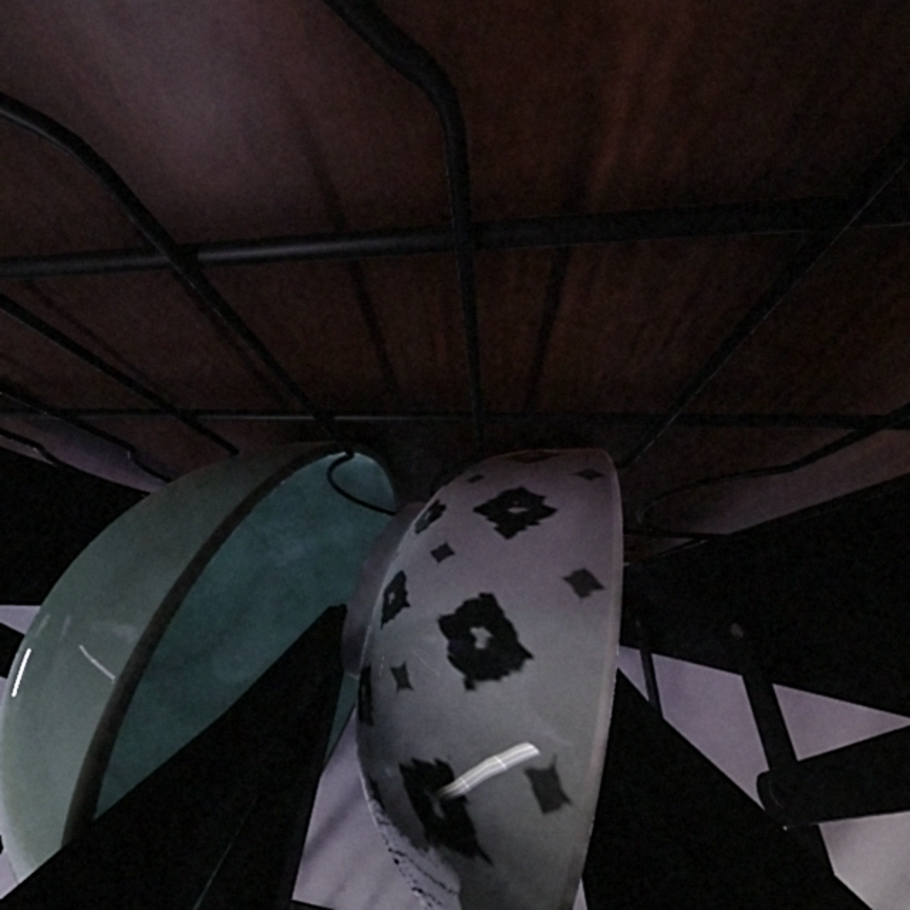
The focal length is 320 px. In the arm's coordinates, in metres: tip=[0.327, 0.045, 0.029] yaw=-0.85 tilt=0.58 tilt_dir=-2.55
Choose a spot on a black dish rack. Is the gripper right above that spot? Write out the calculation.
Black dish rack: pixel (788, 612)
Going straight down, the gripper lands at: (458, 504)
Offset right in the picture ≈ 0.112 m
Offset up in the picture ≈ -0.013 m
Picture right, in the arm's axes = (cos(yaw), sin(yaw)) = (cos(-0.85), sin(-0.85)) = (0.660, -0.751)
Picture up, in the arm's axes = (-sin(yaw), cos(yaw)) = (0.751, 0.660)
Move = offset right · picture right + offset up · picture up = 0.112 · (0.660, -0.751) + (-0.013) · (0.751, 0.660) = (0.064, -0.093) m
New position = tip + move = (0.327, 0.045) + (0.064, -0.093) = (0.391, -0.048) m
Length of the move = √(0.064² + (-0.093)²) = 0.113 m
Lined up (within 0.02 m)? 0.113 ≥ 0.02, so no
